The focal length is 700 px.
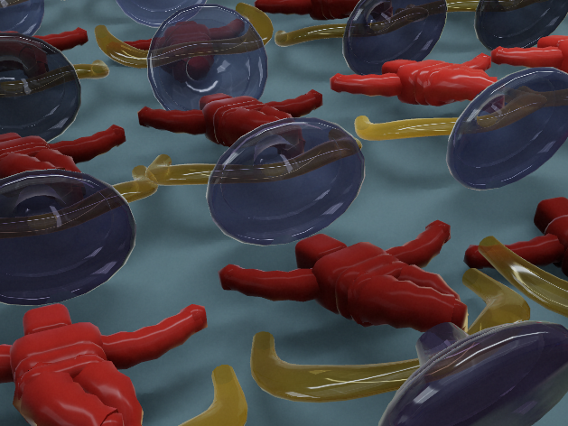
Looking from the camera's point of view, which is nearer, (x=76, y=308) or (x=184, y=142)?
(x=76, y=308)

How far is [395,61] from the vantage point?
21.7 cm

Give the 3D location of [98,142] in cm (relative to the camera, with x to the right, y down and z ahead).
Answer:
(-4.8, -1.9, 18.2)

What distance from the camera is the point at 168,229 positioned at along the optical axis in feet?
0.586

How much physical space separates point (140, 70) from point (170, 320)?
0.440ft

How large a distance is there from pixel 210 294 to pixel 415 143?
85 millimetres

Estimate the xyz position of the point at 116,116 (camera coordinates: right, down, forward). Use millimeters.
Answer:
(-53, -30, 220)

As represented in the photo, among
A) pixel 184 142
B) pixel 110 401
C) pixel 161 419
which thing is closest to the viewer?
pixel 110 401

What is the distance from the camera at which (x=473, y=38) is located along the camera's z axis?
0.267m

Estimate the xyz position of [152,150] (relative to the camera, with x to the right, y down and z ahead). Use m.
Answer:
(-0.039, -0.019, 0.206)

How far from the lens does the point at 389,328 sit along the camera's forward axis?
0.154 m

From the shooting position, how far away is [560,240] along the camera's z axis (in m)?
0.163

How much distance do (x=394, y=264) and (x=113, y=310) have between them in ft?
0.210

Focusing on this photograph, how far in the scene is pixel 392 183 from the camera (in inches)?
7.67

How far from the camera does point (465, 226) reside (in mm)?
181

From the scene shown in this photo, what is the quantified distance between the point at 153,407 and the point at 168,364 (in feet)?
0.035

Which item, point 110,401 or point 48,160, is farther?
point 48,160

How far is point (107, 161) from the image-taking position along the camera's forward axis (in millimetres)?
202

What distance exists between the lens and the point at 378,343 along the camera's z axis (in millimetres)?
150

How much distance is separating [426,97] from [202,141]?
6.7cm

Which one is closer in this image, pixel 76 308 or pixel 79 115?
pixel 76 308

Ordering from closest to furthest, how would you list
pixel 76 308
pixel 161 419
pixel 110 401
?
pixel 110 401, pixel 161 419, pixel 76 308

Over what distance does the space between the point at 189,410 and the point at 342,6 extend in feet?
0.517
